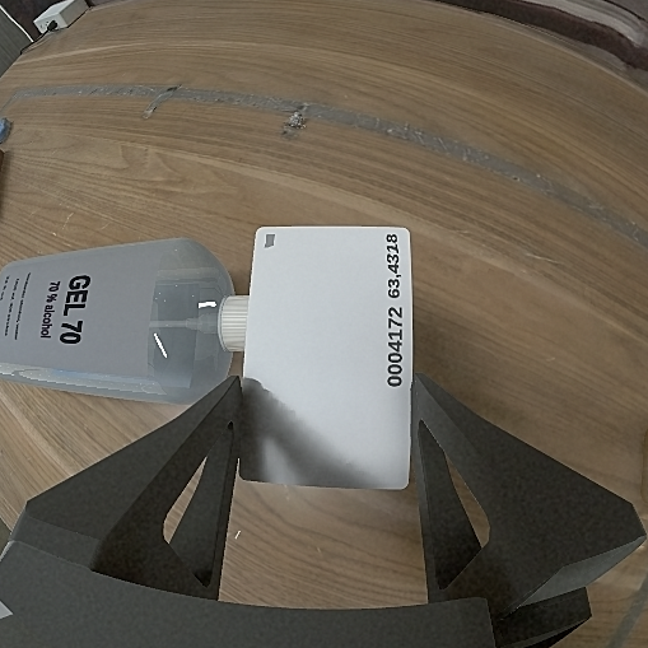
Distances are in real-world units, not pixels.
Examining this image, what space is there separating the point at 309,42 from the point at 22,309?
1.210 ft

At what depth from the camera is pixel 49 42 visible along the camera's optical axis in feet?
1.500

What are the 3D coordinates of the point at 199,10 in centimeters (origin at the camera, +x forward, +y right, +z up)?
(37.2, -17.8, 45.1)

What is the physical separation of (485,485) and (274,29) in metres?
0.468

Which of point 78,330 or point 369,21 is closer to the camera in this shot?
point 78,330

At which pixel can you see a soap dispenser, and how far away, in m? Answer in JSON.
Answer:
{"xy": [164, 313], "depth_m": 0.169}

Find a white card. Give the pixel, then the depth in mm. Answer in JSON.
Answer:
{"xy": [331, 311], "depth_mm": 119}

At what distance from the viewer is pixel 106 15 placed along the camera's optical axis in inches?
17.09

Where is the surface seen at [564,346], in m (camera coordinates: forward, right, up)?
(0.211, 0.162, -0.016)

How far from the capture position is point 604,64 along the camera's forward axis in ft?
0.905

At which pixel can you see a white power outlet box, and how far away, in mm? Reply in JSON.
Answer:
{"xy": [78, 5], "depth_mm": 441}

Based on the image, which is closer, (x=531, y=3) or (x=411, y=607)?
(x=411, y=607)

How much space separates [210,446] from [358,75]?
34.1 centimetres

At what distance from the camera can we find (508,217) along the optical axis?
23.8 centimetres

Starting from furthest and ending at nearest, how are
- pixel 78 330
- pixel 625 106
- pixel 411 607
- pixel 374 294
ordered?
pixel 625 106
pixel 78 330
pixel 374 294
pixel 411 607

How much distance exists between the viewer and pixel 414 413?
0.346ft

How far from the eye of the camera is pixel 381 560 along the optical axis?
192 mm

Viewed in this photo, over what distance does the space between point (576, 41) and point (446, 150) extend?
0.999ft

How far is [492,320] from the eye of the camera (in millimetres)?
222

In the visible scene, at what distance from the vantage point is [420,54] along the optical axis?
29.3 cm
